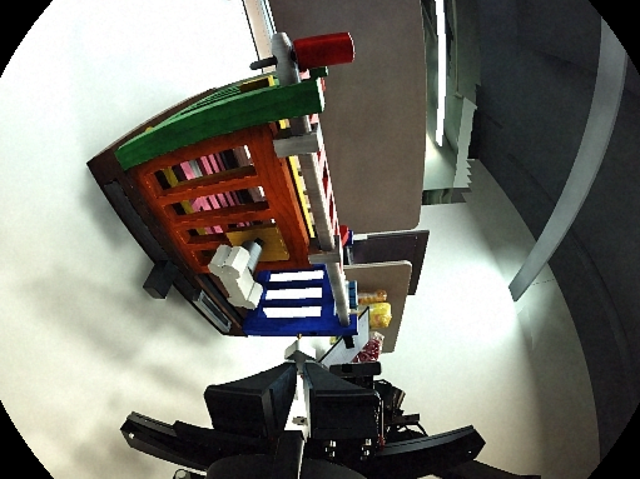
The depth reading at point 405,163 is 63.7 cm.
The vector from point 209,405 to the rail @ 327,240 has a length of 10.0 cm.
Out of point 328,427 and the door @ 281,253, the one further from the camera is the door @ 281,253.
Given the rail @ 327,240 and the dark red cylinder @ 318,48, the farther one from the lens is the rail.
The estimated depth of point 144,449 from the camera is 6.5 cm.
